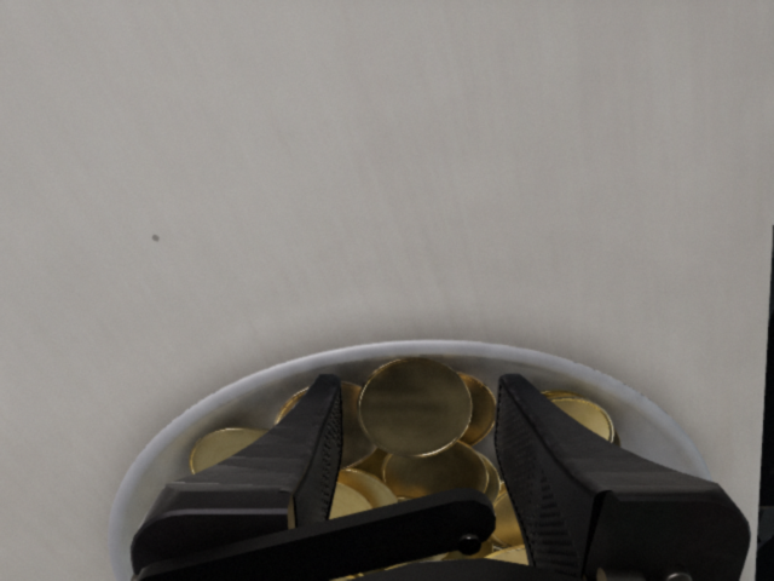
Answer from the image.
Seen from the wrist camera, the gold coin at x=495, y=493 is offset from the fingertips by 1 inch to the right.
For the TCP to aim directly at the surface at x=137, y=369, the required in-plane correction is 3 inches to the left and 0 inches up.
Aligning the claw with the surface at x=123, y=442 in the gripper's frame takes 4 inches to the left and 1 inch down.
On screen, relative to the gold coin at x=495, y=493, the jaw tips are higher.
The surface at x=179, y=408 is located 3 inches from the end effector's fingertips.
